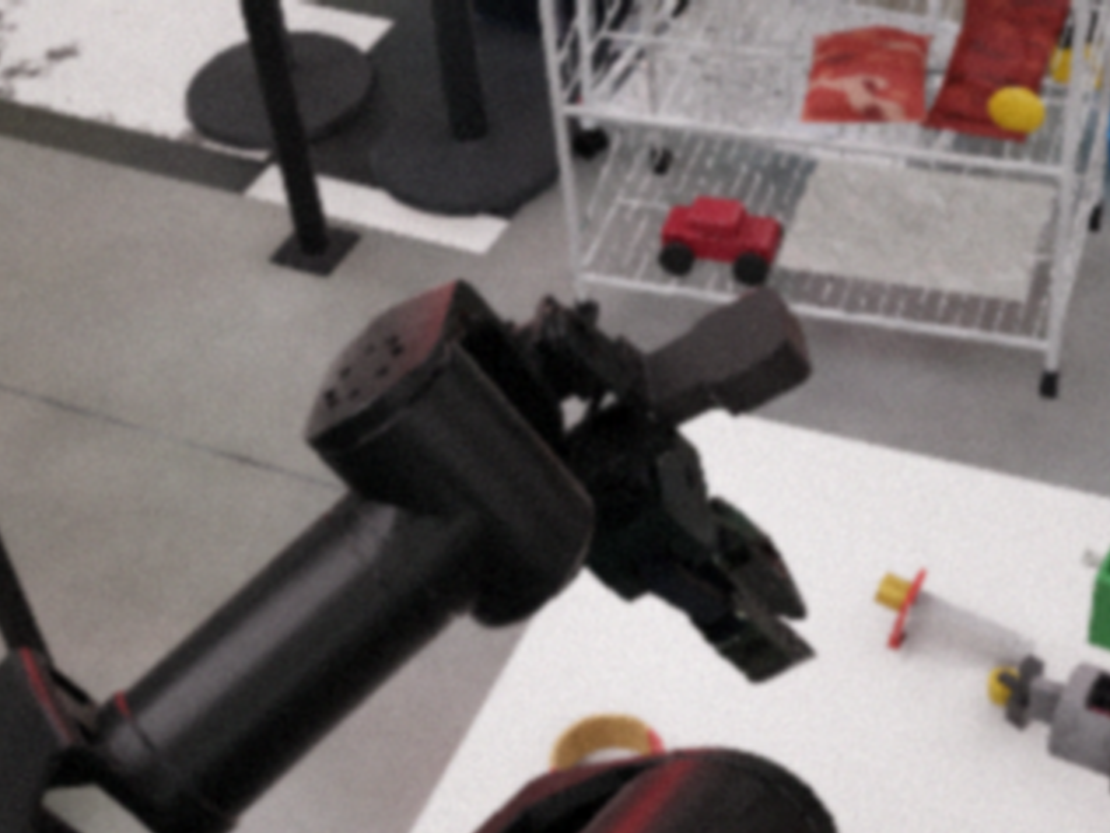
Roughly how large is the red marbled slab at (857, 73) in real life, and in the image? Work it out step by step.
Physical size ~ 14.0 cm
Opposite edges: (808, 73), (927, 73)
Size in pixels = 927 - 808 = 119 px
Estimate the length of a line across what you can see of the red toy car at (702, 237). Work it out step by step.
Physical size ~ 15.5 cm
Opposite edges: (661, 231), (778, 248)
Size in pixels = sqrt((778 - 661)**2 + (248 - 231)**2) = 118 px
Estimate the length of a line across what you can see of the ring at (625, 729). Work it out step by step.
Physical size ~ 6.7 cm
Opposite edges: (553, 746), (654, 728)
Size in pixels = sqrt((654 - 553)**2 + (746 - 728)**2) = 103 px
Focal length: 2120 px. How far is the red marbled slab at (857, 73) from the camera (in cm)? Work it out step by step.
Distance from the camera = focal length * physical size / size in pixels = 2120 * 14.0 / 119 = 249.4 cm
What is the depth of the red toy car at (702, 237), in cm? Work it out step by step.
Distance from the camera = focal length * physical size / size in pixels = 2120 * 15.5 / 118 = 278.5 cm
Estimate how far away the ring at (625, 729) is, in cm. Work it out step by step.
Distance from the camera = focal length * physical size / size in pixels = 2120 * 6.7 / 103 = 137.9 cm
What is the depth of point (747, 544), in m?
1.139
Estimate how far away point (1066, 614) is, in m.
1.459
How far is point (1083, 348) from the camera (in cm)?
281.2
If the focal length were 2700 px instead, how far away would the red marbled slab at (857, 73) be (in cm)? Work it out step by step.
Distance from the camera = focal length * physical size / size in pixels = 2700 * 14.0 / 119 = 317.6 cm
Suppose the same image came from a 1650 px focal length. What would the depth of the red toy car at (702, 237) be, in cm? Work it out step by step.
Distance from the camera = focal length * physical size / size in pixels = 1650 * 15.5 / 118 = 216.7 cm
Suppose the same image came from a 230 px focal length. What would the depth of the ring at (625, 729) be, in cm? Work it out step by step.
Distance from the camera = focal length * physical size / size in pixels = 230 * 6.7 / 103 = 15.0 cm
